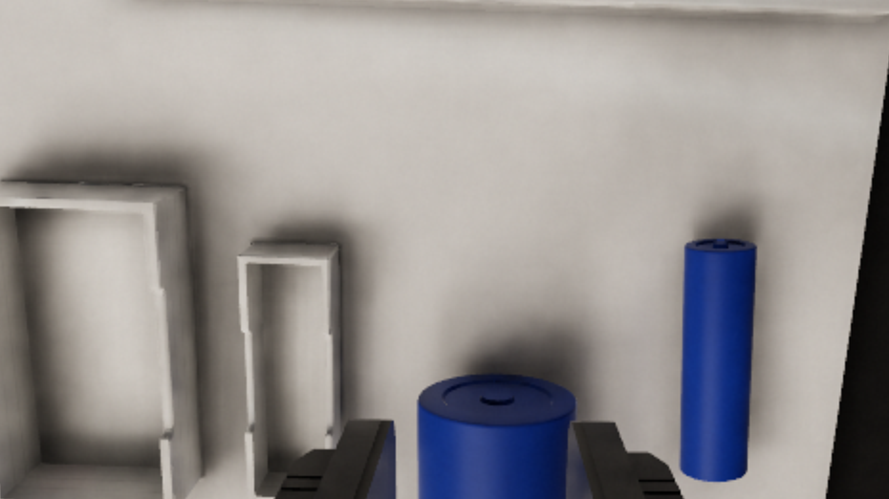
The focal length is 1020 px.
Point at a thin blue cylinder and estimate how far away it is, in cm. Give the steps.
Position in the image: (704, 282)
Opposite edges: (710, 481), (721, 239)
Apparent size = sqrt((721 - 710)**2 + (481 - 239)**2) = 242 px
Actual size ~ 5.1 cm
Depth = focal length * actual size / apparent size = 1020 * 5.1 / 242 = 21.5 cm
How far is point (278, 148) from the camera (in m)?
0.211
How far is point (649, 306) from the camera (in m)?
0.220
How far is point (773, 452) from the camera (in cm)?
23.0
